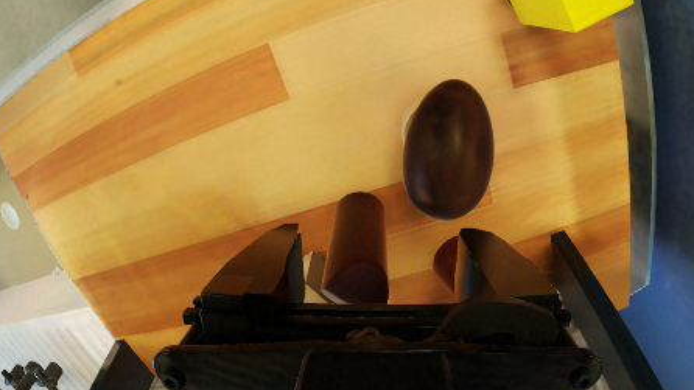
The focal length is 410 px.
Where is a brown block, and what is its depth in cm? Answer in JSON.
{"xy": [347, 258], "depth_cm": 16.0}
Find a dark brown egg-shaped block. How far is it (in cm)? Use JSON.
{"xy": [452, 126], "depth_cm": 15.5}
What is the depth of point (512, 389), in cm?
7.8
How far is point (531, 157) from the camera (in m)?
0.211
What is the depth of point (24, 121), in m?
0.192
